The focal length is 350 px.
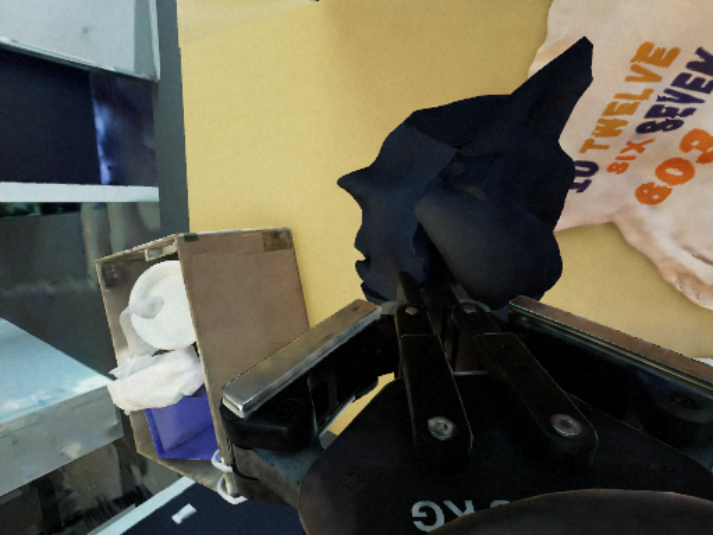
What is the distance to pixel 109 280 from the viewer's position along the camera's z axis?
2.675ft

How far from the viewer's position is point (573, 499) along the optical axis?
0.039 m

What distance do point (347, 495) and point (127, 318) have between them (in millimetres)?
753

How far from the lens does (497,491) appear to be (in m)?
0.066

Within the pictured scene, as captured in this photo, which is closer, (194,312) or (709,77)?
(709,77)

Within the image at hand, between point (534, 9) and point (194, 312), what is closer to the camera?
point (534, 9)

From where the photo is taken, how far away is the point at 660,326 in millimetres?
451

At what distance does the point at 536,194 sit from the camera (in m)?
0.209

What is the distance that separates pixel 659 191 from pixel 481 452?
51.1 centimetres

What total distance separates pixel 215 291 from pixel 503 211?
583 millimetres

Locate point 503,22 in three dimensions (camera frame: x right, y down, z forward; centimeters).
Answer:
(20.9, -34.8, 49.9)

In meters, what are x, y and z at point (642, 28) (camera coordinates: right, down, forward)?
(0.314, -0.262, 0.384)

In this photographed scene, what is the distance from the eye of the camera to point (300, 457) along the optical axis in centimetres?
8.1

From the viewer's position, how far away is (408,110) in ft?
1.964

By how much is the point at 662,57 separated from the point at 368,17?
44.1 cm

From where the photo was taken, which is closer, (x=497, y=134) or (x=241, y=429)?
(x=241, y=429)

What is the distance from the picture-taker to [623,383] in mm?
97
